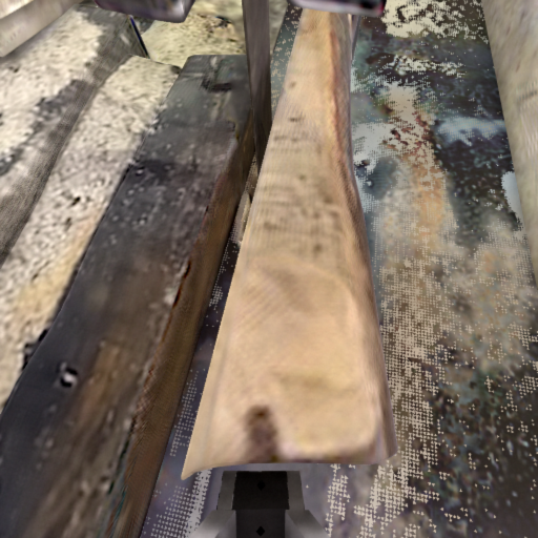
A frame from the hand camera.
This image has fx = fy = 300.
Q: Could you estimate how far the point at [468, 508] is from the fingertips of the gripper, in mm? Return JSON.
A: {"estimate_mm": 140}
Q: How would the gripper need to translate, in its own coordinates, for its tips to touch the point at [218, 178], in mm? Return JSON. Use signs: + is right and down and forward.
A: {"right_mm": -34, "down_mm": -127, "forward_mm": 125}
Q: Looking at the wrist camera feed, what's the up/down separation between the point at [359, 57] and the gripper's pointing line, in mm? Return JSON. Positive means down.
A: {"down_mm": -282}
Q: Relative to the gripper, is the point at [359, 57] on the left? Return JSON.
A: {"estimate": false}
Q: Teleop check — nudging the hand 100 millimeters forward, would it still be short of the point at [359, 57]? Return JSON.
A: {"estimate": true}
